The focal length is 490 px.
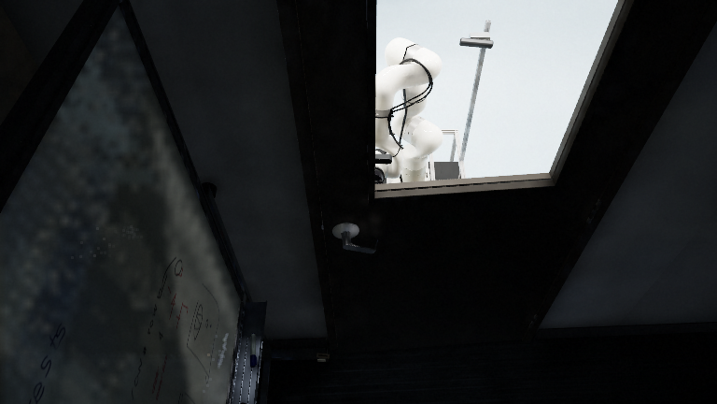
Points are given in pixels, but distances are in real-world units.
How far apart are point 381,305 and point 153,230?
47.19 inches

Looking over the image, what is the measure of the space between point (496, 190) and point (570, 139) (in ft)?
0.85

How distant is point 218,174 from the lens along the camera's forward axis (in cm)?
148.8

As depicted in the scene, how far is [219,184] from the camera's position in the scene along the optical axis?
152.3 centimetres

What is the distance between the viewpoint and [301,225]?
1.70m

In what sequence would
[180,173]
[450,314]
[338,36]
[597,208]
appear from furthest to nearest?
[450,314], [597,208], [180,173], [338,36]

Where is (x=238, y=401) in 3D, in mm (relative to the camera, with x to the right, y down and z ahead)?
(-397, 660, 1638)

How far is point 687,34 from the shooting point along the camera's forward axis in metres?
1.17

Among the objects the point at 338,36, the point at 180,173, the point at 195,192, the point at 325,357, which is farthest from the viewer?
the point at 325,357

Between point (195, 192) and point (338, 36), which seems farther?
point (195, 192)

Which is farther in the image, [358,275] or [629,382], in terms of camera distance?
[629,382]

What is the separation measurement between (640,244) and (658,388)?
2.939 ft

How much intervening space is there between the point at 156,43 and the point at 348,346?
166.7 cm

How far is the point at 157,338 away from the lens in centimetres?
107.5

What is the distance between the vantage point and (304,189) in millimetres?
1553

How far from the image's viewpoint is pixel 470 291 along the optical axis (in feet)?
6.69

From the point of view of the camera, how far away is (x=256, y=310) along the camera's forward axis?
1852mm

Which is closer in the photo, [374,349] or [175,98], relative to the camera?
[175,98]

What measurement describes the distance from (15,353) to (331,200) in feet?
3.24

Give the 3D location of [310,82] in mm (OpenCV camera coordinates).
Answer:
(-116, -287, 1192)

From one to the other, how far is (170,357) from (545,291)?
1.55 meters

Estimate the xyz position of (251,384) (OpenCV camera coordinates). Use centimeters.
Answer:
(-36.2, 61.8, 167.3)

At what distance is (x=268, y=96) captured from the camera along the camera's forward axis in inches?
50.14
